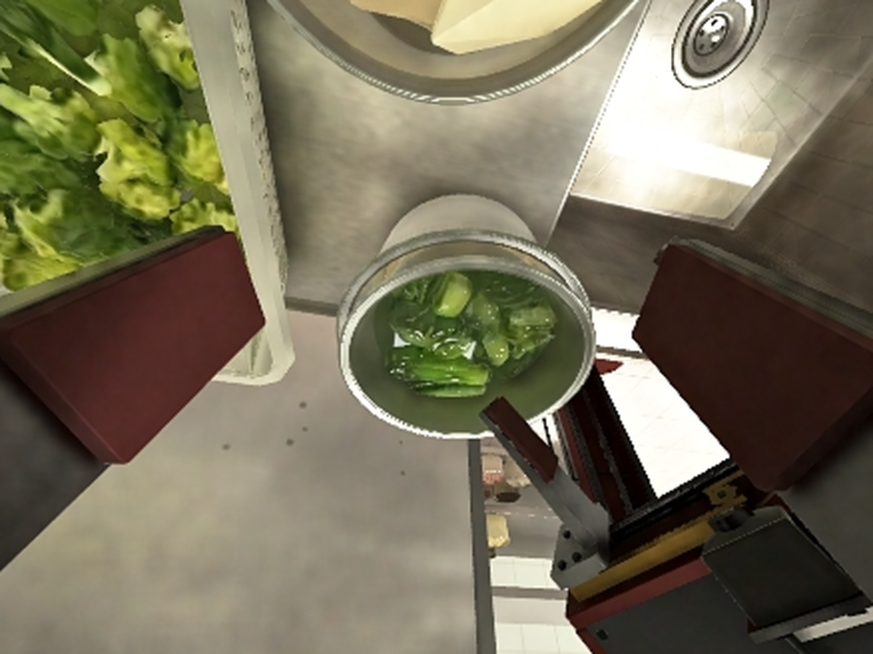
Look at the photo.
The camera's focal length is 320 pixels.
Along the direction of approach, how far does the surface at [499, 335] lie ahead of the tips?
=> About 12.8 centimetres.
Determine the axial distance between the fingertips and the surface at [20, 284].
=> About 14.4 centimetres.
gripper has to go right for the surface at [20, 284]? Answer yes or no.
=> No.
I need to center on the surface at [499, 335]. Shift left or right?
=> Right.
